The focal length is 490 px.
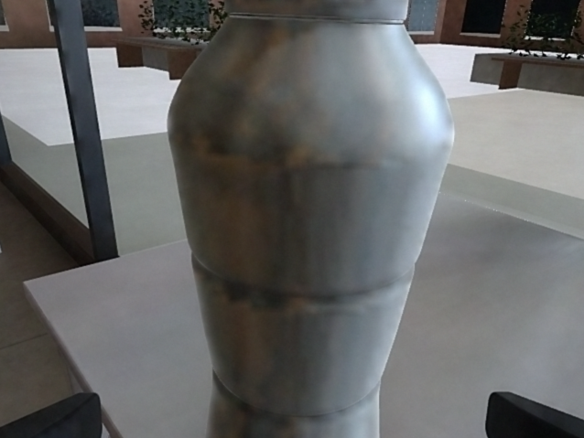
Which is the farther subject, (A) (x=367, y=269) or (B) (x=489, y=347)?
(B) (x=489, y=347)

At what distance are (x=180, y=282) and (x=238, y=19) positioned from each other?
0.822 feet

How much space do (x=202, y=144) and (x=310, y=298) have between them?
3.8 cm

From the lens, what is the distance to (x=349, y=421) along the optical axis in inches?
4.97

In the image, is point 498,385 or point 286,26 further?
point 498,385

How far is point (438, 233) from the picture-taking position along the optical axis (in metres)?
0.423

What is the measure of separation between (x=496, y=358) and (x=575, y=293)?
11.2cm

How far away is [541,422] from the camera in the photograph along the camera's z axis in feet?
0.284

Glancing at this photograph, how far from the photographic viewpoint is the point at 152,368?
0.243 meters

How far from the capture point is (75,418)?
3.47 inches

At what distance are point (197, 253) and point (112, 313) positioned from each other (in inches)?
7.98

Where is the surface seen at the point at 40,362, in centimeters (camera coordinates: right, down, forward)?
(-72.0, 41.5, 135.6)

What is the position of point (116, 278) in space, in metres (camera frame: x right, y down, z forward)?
(-0.120, 0.042, 0.330)

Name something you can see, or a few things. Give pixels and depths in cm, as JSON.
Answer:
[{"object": "bottle", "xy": [314, 228], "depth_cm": 9.5}]

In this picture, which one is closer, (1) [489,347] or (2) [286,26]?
(2) [286,26]

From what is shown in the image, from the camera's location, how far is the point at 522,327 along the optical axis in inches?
11.40

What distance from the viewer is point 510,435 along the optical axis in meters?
0.096

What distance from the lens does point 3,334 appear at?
147.8 cm
